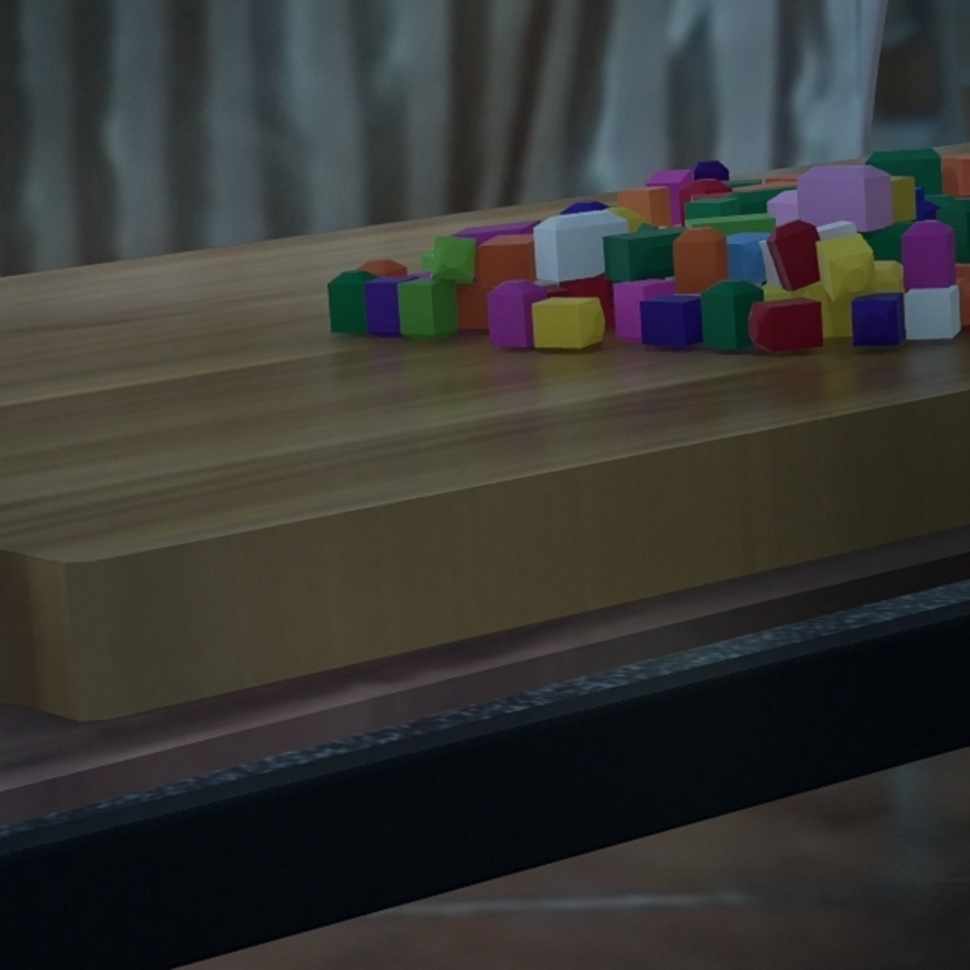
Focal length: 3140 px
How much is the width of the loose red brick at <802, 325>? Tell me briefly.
Around 1.3 cm, I'd say.
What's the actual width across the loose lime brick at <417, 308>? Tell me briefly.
It's about 1.1 cm across.
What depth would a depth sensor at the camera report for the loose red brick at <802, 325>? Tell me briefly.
Roughly 54.9 cm.
